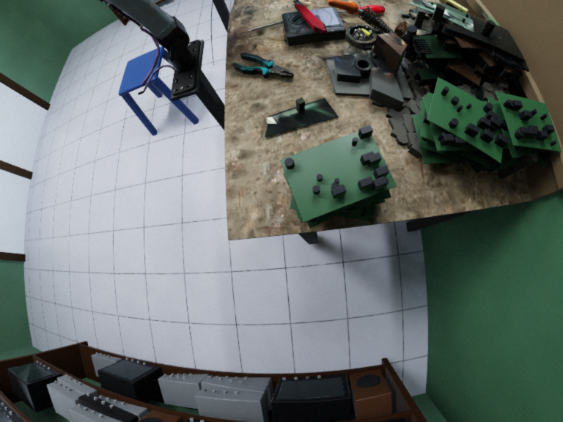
<question>Guess how far the dark grey block seen at x=388, y=91 is from the lens.</question>
<answer>450 millimeters</answer>
<question>i need the depth for the dark green board seen at x=319, y=110</question>
<answer>512 millimeters</answer>
<question>Let me know the depth of the point at x=160, y=154.</question>
<answer>1560 millimeters</answer>
<question>Which object has the greater depth, the point at x=388, y=250 or the red utility knife seen at x=302, y=11?</question>
<answer>The point at x=388, y=250</answer>
<question>Quick one: depth of the grey metal plate seen at x=362, y=86?</question>
<answer>501 millimeters</answer>
<question>I'm trying to tell which is farther from the camera, the point at x=297, y=100 or the point at x=410, y=406.</question>
<answer>The point at x=410, y=406</answer>
